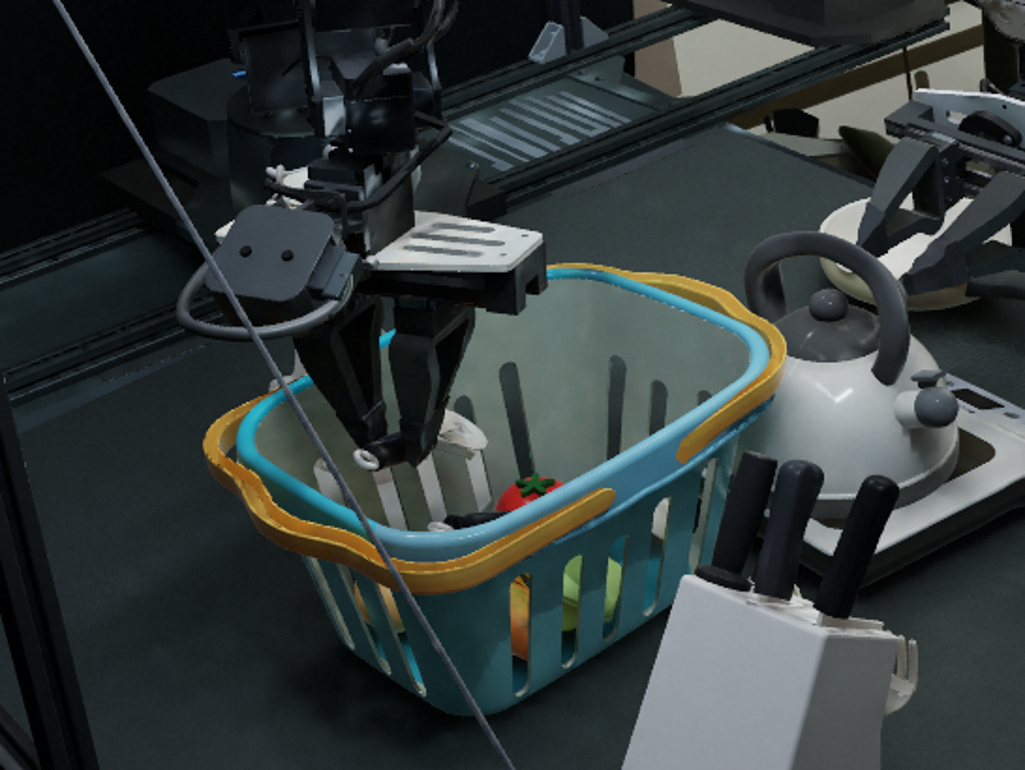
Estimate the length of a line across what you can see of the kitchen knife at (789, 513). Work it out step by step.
Real size ≈ 5.7 cm
Edge pixels: (771, 602), (800, 460)
Size in the image = √((800 - 771)² + (602 - 460)²) = 145 px
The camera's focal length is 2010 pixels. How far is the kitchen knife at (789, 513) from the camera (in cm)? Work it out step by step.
Distance = focal length · real size / size in the image = 2010 · 5.7 / 145 = 79.0 cm
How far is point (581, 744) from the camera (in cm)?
93.0
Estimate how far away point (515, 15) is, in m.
1.685
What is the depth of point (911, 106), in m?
1.109
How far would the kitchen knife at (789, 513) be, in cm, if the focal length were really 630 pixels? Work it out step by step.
Distance = focal length · real size / size in the image = 630 · 5.7 / 145 = 24.8 cm
